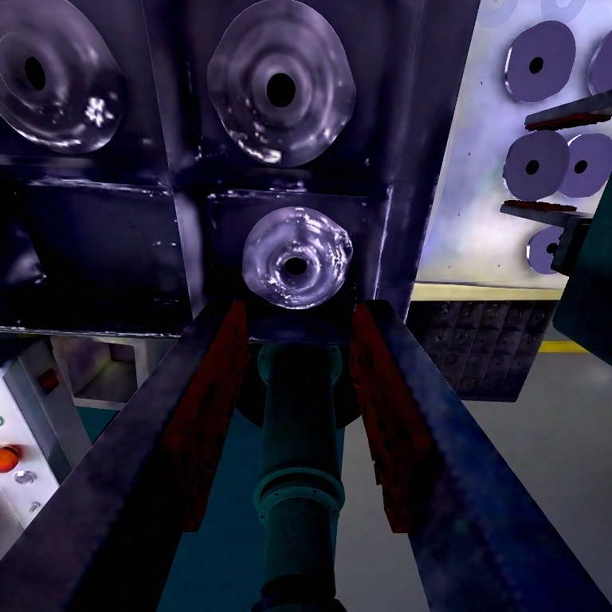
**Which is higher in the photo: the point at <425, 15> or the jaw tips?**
the point at <425, 15>

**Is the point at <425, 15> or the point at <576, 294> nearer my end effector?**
point at <425, 15>

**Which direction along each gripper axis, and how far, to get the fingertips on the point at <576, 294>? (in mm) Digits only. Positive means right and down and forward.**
(121, 14, 58)

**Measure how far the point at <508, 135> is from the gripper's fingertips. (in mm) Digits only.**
233

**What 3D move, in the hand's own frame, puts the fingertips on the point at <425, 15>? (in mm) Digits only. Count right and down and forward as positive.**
(31, -71, 33)

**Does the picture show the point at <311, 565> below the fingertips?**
yes

